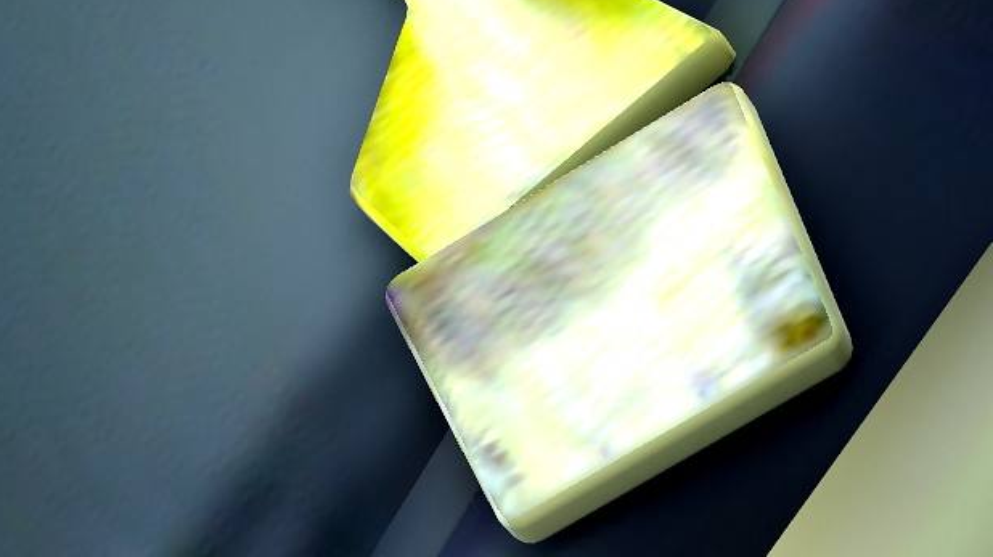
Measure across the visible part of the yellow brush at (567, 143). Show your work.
Physical size ≈ 5.9 cm
Edge pixels: (374, 222), (708, 86)
Size in pixels = √((708 − 374)² + (222 − 86)²) = 361 px
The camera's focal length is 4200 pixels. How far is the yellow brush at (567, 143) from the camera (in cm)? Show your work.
Distance = focal length × physical size ÷ size in pixels = 4200 × 5.9 ÷ 361 = 68.6 cm
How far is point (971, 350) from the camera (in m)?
0.640
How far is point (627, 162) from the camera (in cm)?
67.6
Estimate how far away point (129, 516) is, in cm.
70.3
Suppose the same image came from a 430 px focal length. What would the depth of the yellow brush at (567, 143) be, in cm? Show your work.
Distance = focal length × physical size ÷ size in pixels = 430 × 5.9 ÷ 361 = 7.0 cm
